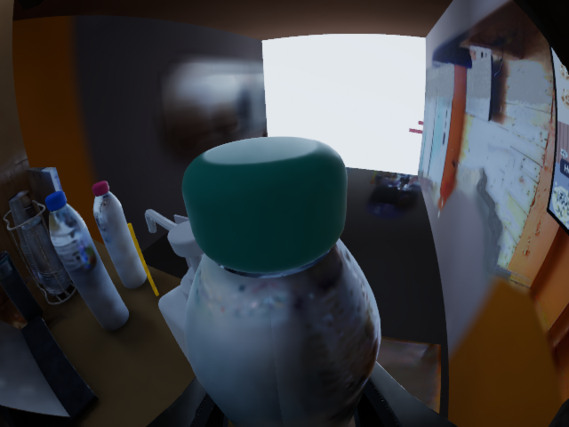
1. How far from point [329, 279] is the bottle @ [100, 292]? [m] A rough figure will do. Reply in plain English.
The bottle @ [100, 292] and point [329, 279] sit about 0.36 m from each other.
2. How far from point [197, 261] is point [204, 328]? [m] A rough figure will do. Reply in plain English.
Point [204, 328] and point [197, 261] sit about 0.12 m from each other.
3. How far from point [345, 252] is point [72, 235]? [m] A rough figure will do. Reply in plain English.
Point [72, 235] and point [345, 252] sit about 0.33 m from each other.
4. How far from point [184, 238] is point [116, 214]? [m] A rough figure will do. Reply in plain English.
Point [116, 214] and point [184, 238] sit about 0.28 m from each other.
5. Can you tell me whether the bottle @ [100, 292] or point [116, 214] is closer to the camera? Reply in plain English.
Out of the bottle @ [100, 292] and point [116, 214], closest to the camera is the bottle @ [100, 292].
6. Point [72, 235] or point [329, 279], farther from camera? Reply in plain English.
Between point [329, 279] and point [72, 235], the one that lies farther from the camera is point [72, 235].
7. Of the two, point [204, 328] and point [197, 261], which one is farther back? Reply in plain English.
As for point [204, 328] and point [197, 261], the farther away is point [197, 261].
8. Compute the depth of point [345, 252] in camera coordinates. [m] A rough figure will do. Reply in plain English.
The range from the camera to point [345, 252] is 0.05 m.
